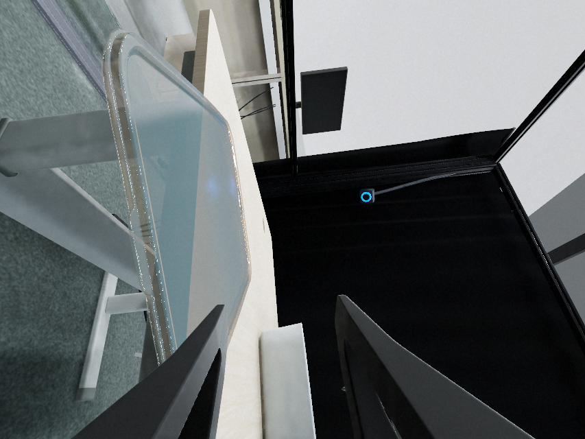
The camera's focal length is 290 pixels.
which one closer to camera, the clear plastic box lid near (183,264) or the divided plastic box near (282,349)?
the clear plastic box lid
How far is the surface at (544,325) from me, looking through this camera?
1.54 m
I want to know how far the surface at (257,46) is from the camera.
1.58 m
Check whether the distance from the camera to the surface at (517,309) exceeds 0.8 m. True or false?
true
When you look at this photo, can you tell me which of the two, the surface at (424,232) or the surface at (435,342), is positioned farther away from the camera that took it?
the surface at (424,232)
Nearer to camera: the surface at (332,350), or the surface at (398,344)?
the surface at (398,344)
